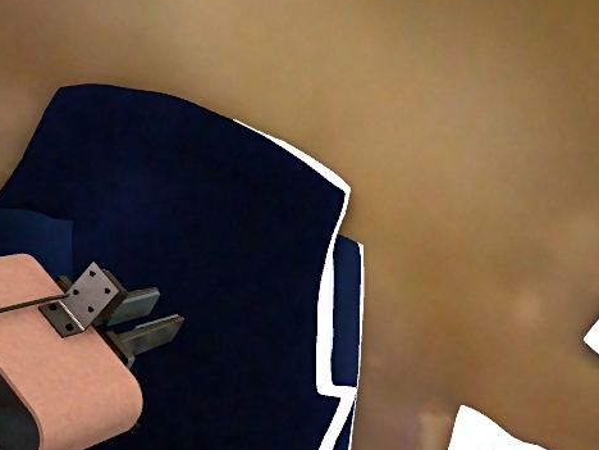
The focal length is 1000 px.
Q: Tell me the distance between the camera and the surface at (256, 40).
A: 885mm
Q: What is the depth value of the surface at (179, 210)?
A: 829mm
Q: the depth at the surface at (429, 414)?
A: 844mm
